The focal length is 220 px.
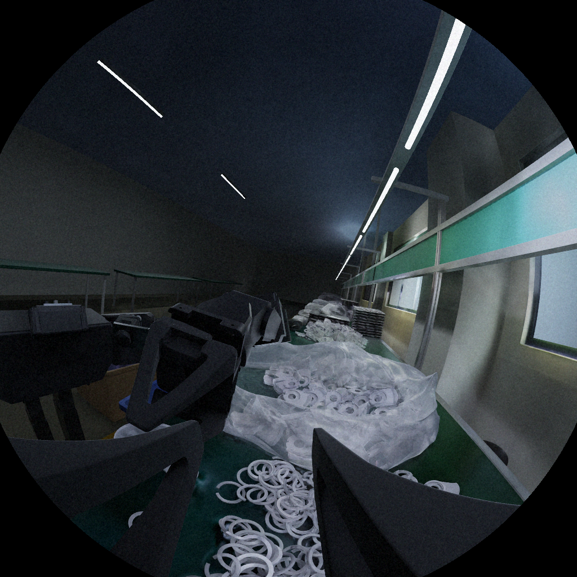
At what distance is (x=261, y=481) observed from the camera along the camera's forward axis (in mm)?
276

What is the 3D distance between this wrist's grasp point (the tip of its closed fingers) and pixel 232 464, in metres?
0.402

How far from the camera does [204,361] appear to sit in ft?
0.426

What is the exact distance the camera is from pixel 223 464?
31.7cm

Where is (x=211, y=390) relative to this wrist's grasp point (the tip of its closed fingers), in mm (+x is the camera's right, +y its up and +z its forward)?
(-49, -27, 90)

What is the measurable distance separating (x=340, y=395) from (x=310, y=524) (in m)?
0.411

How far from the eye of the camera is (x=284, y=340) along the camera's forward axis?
519 millimetres

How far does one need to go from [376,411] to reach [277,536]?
0.439 meters

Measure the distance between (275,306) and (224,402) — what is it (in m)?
0.299

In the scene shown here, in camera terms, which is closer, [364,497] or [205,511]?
[364,497]

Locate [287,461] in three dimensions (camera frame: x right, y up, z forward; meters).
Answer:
(-0.003, -0.356, 0.355)

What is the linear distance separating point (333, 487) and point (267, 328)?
0.912 feet

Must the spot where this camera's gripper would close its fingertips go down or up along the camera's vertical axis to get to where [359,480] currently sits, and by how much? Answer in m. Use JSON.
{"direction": "up", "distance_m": 0.021}

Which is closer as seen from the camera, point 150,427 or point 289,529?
point 150,427

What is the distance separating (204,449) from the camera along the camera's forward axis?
1.127ft

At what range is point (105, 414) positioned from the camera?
3.051 feet

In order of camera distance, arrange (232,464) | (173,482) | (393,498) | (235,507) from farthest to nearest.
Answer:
(232,464) → (235,507) → (173,482) → (393,498)

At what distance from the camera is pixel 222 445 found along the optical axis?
37.0 centimetres

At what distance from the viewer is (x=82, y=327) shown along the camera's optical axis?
0.663 ft

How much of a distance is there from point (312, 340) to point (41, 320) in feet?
4.921

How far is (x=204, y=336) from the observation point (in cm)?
14.0

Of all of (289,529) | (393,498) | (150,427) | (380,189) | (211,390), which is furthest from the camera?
(380,189)

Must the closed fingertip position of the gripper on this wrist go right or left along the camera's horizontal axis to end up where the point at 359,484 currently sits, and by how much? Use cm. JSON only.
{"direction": "right", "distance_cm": 2.3}

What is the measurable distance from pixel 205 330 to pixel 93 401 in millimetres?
1701

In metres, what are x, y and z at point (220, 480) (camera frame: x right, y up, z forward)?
(-0.121, -0.343, 0.271)

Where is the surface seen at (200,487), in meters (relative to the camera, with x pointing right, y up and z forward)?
(-0.150, -0.338, 0.241)

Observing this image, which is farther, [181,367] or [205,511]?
[205,511]
